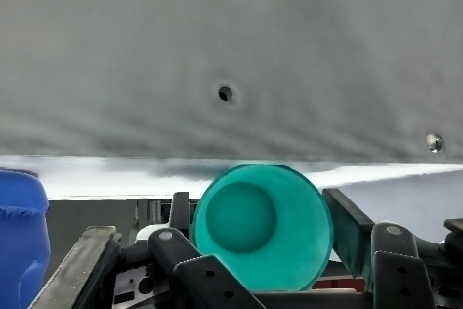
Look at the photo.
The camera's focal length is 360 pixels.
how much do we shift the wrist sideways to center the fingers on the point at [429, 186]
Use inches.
Roughly 3.8 inches to the right for the point at [429, 186].
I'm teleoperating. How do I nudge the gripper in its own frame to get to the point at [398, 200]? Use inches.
In the end effector's own frame, reaching the point at [398, 200] takes a move of 3.6 inches to the right, 0.6 inches down and 1.4 inches forward.
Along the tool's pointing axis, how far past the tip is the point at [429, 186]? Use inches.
Close to 0.9 inches.
